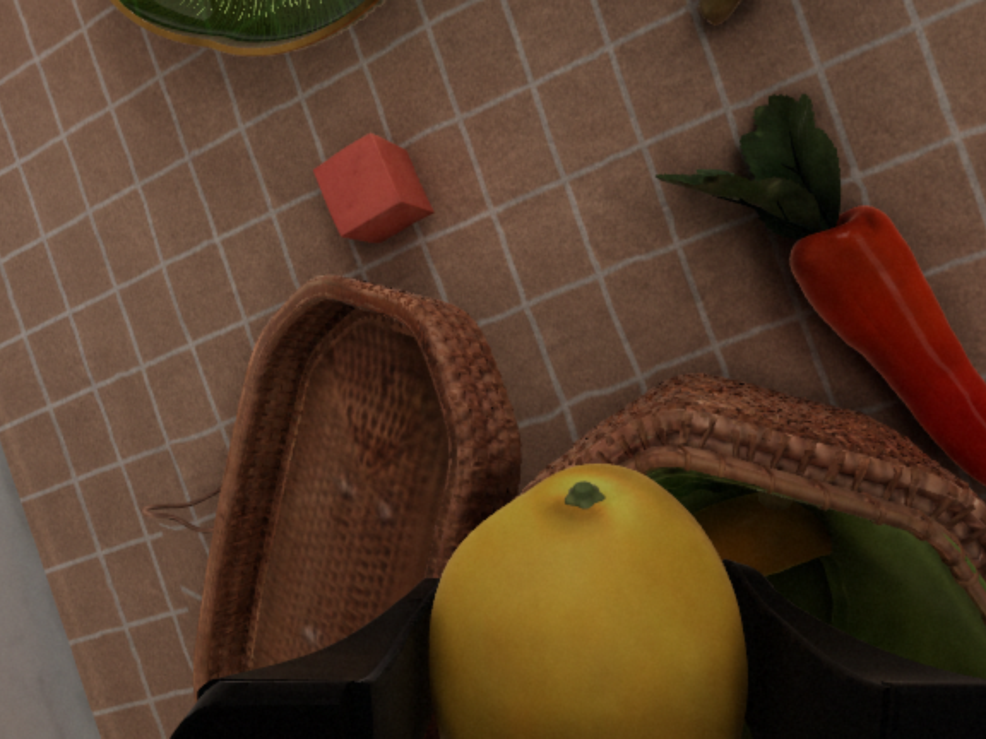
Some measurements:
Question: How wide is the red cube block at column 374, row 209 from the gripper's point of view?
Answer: 0.047 m

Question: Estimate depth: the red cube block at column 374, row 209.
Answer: 0.317 m

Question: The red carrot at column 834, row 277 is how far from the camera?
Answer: 0.263 m

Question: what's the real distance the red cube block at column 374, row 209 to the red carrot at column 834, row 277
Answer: 0.199 m

